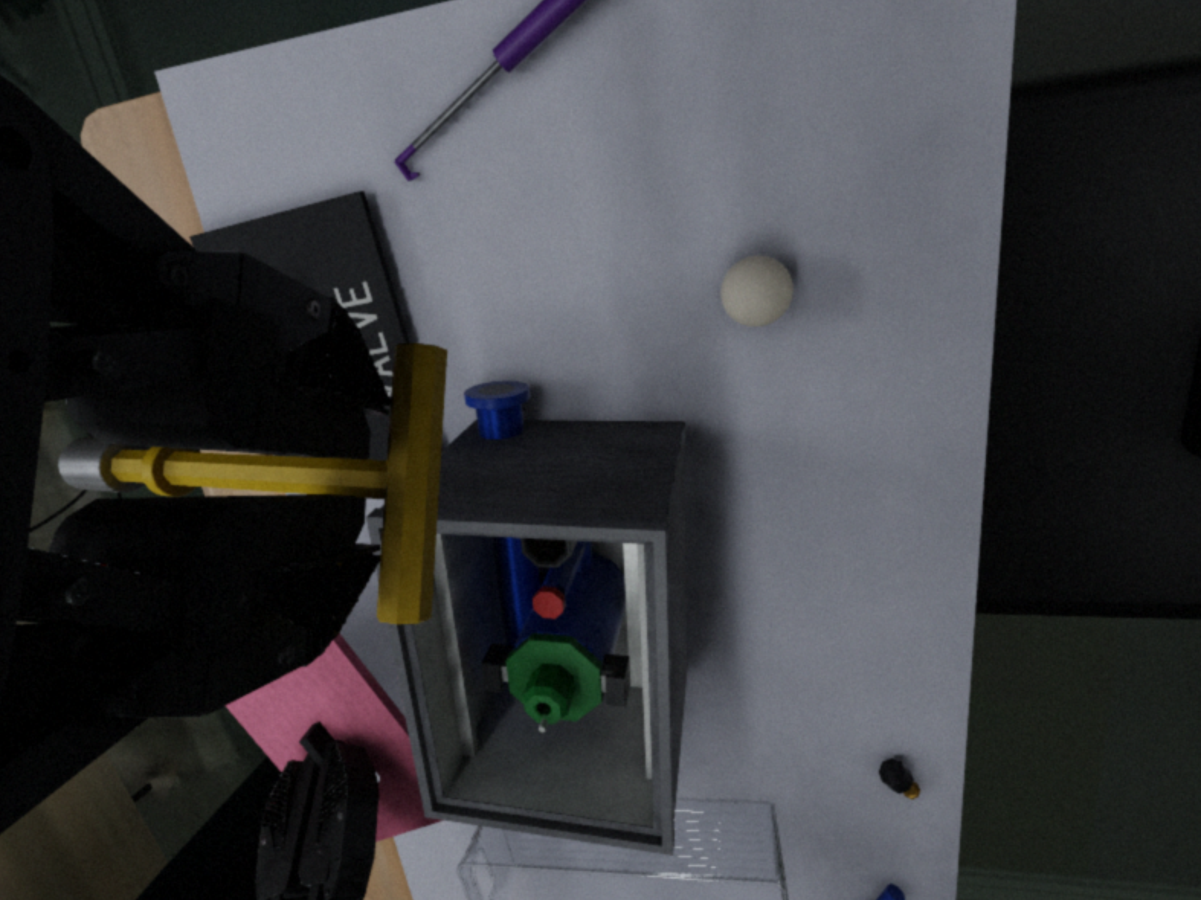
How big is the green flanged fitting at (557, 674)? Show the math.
True size ≈ 4.8 cm
Opposite edges: (521, 702), (589, 651)
Size in pixels = sqrt((589 - 521)^2 + (702 - 651)^2) = 85 px
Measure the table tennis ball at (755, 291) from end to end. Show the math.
True size ≈ 3.9 cm
Opposite edges: (720, 291), (793, 291)
Size in pixels = 793 - 720 = 73 px
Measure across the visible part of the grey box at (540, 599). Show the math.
True size ≈ 24.4 cm
Opposite edges: (522, 832), (554, 421)
Size in pixels = sqrt((554 - 522)^2 + (832 - 421)^2) = 412 px
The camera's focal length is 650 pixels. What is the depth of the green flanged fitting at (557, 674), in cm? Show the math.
Distance from the camera = focal length * true size / size in pixels = 650 * 4.8 / 85 = 36.7 cm
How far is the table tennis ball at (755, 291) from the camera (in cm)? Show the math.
Distance from the camera = focal length * true size / size in pixels = 650 * 3.9 / 73 = 34.7 cm
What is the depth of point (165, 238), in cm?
11.1
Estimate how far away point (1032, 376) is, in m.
0.654
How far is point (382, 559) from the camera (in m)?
0.177
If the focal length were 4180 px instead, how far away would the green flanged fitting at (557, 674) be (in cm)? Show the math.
Distance from the camera = focal length * true size / size in pixels = 4180 * 4.8 / 85 = 236.0 cm
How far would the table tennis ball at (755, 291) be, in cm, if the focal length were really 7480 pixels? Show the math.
Distance from the camera = focal length * true size / size in pixels = 7480 * 3.9 / 73 = 399.6 cm
